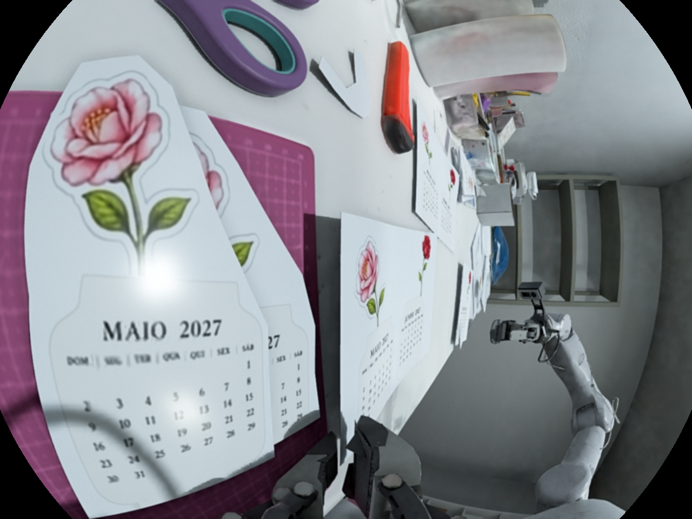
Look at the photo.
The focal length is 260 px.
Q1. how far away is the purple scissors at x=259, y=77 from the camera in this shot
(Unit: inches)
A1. Maybe 3.2 in.

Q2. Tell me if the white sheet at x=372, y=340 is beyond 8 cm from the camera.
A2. Yes.

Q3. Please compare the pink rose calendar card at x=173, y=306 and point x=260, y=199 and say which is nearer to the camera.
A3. Pretty sure it's the pink rose calendar card at x=173, y=306.

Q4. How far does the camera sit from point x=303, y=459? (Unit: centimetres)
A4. Roughly 9.6 cm from the viewpoint.

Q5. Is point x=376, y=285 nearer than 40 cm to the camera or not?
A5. Yes.

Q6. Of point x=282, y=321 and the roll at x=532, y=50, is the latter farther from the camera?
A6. Yes.

